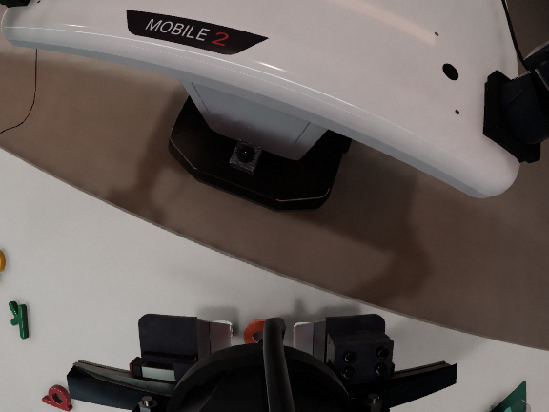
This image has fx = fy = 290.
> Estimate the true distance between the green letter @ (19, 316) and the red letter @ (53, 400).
7.9 centimeters.
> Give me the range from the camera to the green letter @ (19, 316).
16.5 centimeters.
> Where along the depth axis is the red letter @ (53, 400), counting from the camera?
15.8 centimeters.
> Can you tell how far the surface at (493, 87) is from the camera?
19.8 centimeters.
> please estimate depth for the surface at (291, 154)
78.0 centimeters.
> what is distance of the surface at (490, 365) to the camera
18.6 centimeters.
